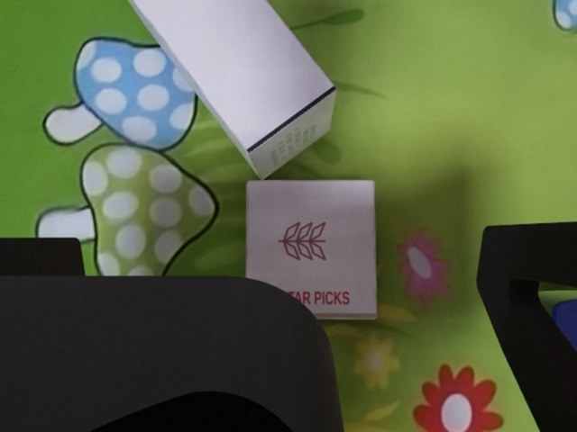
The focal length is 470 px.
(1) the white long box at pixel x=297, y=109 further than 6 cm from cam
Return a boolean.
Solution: true
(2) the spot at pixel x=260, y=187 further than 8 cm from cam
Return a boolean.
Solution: true
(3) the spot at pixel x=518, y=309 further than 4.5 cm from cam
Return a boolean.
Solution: true
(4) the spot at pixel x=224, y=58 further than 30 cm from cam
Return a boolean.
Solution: false
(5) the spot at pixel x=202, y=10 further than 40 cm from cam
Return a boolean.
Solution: false
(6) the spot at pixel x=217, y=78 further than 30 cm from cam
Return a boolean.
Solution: false
